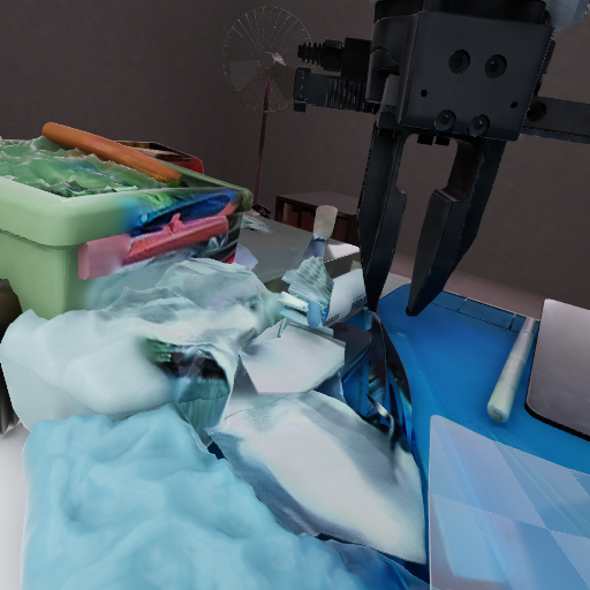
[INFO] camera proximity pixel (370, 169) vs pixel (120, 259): Pixel (120, 259).
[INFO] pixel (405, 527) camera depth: 92 mm.
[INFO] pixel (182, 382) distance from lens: 94 mm.
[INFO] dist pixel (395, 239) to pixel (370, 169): 27 mm.
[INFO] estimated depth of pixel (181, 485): 76 mm.
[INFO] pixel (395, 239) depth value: 154 mm.
